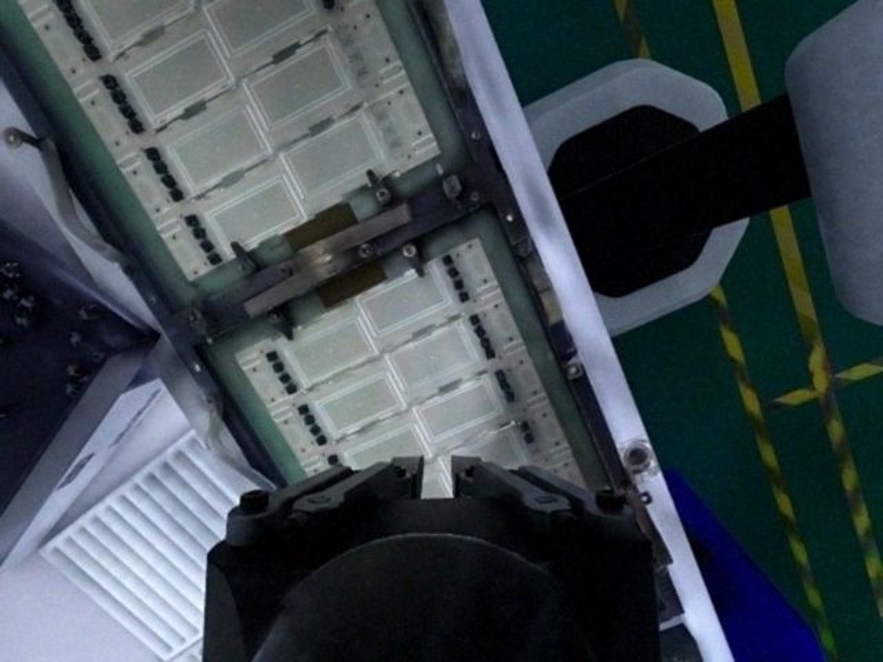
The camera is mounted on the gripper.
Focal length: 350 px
Question: Distance, please: fingertips to the shallow black parts bin at (44, 455). (in metres) Reply in plain English.
Answer: Looks like 0.242m.

Question: camera to the pale rectangular panel at (384, 135) distance pls
(in metres) Reply in plain English.
Answer: It's about 0.218m away.

Question: What does the arm have to do, in the gripper's frame, to bring its fingertips to point (193, 293) in metres? Reply in plain English.
Answer: I'd say 0.166m to the left, 0.100m up and 0.040m forward.

